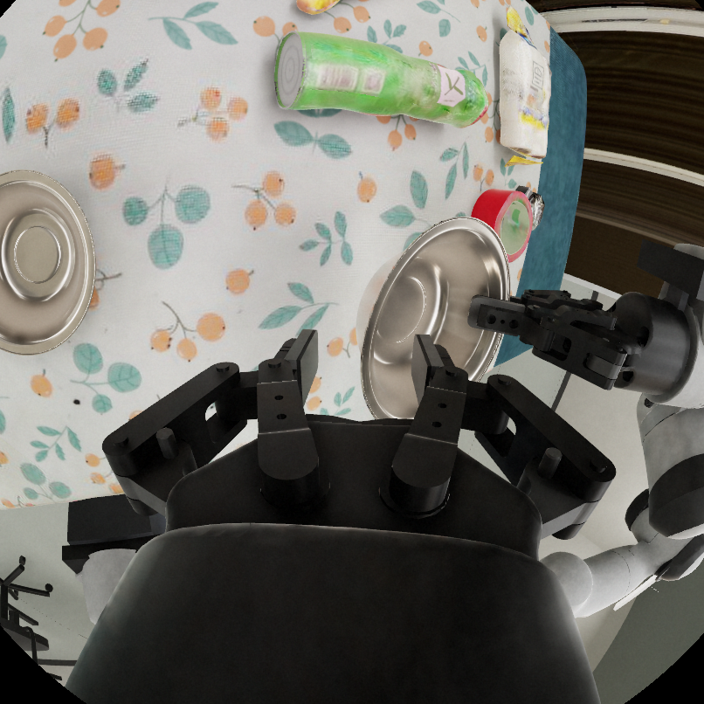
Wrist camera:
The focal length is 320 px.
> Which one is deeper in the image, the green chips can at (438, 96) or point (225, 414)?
The green chips can at (438, 96) is further.
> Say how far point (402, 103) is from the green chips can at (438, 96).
Close to 3.9 cm.
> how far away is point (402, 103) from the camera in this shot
That's 20.9 cm.
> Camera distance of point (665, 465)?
Point (665, 465) sits about 18.1 cm away.
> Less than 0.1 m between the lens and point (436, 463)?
Yes.
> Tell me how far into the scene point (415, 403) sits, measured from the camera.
Depth: 19.9 cm.
